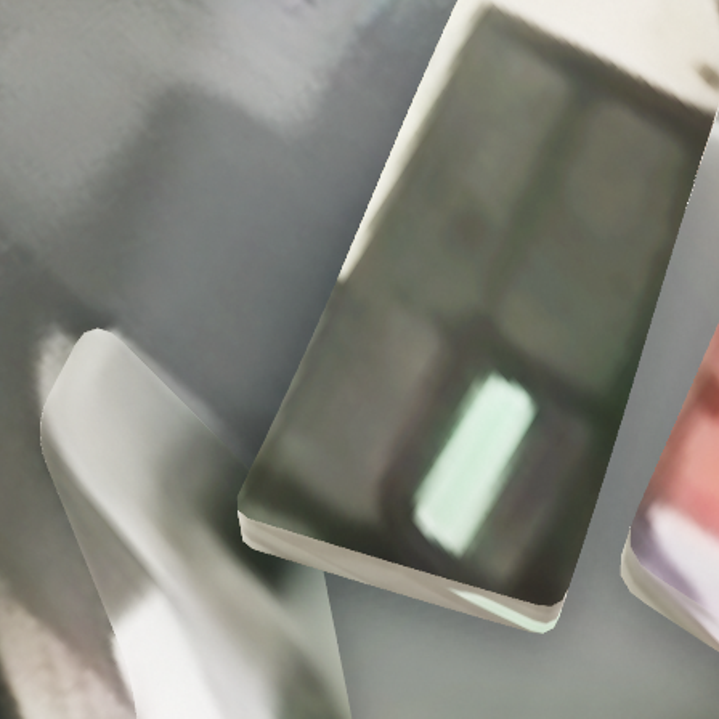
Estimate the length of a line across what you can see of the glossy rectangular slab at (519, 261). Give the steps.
Actual size: about 4.8 cm
Endpoints: (366, 210), (656, 307)
Apparent size = sqrt((656 - 366)^2 + (307 - 210)^2) = 306 px
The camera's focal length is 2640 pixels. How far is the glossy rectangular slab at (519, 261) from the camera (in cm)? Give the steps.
Distance = focal length * actual size / apparent size = 2640 * 4.8 / 306 = 41.4 cm
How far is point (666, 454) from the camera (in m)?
0.402
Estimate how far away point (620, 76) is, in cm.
42.1
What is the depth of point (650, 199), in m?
0.416
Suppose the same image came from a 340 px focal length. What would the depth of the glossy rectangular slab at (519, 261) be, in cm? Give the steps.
Distance = focal length * actual size / apparent size = 340 * 4.8 / 306 = 5.3 cm
